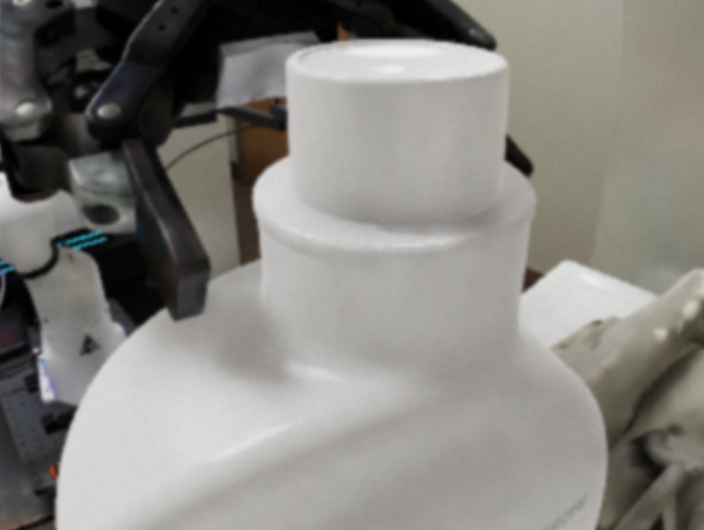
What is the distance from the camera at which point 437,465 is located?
12.8 centimetres

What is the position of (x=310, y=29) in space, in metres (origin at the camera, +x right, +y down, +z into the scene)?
(-0.011, -0.068, 0.169)

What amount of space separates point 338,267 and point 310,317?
15mm

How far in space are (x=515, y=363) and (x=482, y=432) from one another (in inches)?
0.66

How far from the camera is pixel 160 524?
11.0cm

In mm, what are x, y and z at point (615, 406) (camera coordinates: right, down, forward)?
(149, 80, 321)

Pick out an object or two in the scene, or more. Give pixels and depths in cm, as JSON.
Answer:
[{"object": "white laundry detergent jug", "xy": [295, 419], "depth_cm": 11.4}]

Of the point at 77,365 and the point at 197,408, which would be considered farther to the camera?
the point at 77,365

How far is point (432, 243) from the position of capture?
109mm

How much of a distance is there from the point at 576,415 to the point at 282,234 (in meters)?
0.083

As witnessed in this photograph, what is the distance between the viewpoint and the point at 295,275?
0.119 metres

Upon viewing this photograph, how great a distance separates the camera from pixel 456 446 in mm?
127

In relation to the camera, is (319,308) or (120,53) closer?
(319,308)

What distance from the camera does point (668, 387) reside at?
0.339 metres

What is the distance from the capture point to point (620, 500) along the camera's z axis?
1.023 feet

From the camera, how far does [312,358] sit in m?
0.124

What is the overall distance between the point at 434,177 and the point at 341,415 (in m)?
0.047

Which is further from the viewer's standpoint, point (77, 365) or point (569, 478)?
point (77, 365)
